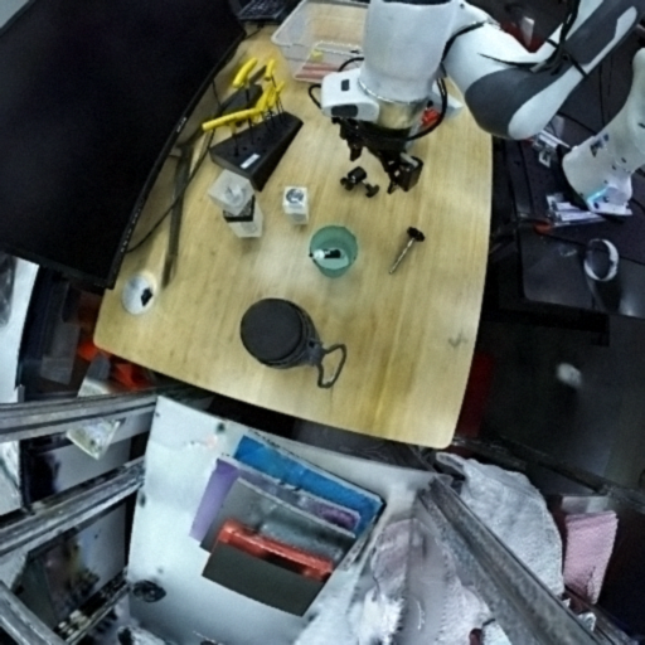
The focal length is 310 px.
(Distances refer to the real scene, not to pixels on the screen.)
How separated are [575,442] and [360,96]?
186.0 centimetres

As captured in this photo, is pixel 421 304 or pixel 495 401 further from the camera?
pixel 495 401

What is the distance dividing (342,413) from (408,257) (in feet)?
1.00

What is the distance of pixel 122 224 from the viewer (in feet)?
1.55

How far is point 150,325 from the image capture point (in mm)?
551

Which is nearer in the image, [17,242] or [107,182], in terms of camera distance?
[17,242]

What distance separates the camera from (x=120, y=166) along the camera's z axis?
0.42 metres

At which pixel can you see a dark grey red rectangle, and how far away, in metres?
(263,572), 0.389 metres

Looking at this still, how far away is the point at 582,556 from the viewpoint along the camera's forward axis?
16.68 inches

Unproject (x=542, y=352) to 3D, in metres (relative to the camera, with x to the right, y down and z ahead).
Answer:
(1.092, 0.147, 1.296)

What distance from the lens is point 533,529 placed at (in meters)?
0.46

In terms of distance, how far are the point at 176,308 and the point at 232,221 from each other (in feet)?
0.65

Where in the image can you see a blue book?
(323, 479)

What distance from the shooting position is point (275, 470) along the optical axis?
1.620 feet

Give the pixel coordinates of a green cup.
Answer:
(336, 234)

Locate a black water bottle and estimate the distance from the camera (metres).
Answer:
(314,350), 0.337 metres

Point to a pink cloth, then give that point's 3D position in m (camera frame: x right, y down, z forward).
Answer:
[583, 533], at (0.627, 0.506, 0.443)

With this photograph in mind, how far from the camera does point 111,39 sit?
282mm

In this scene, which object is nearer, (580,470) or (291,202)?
(291,202)

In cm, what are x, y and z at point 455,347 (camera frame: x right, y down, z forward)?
(24.0, 4.4, 53.3)

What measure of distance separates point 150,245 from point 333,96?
0.47 meters

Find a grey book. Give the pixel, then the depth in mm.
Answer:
(246,502), 442 mm

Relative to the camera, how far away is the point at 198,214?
575 millimetres
